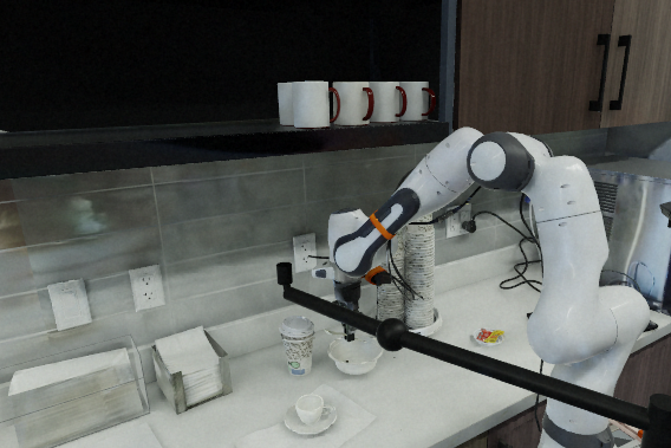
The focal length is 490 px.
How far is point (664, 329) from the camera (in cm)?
155.3
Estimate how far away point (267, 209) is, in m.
1.36
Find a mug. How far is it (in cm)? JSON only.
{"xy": [307, 106], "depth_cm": 102.6}
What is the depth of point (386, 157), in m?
1.54
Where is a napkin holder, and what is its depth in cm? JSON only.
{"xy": [178, 404], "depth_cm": 115.5}
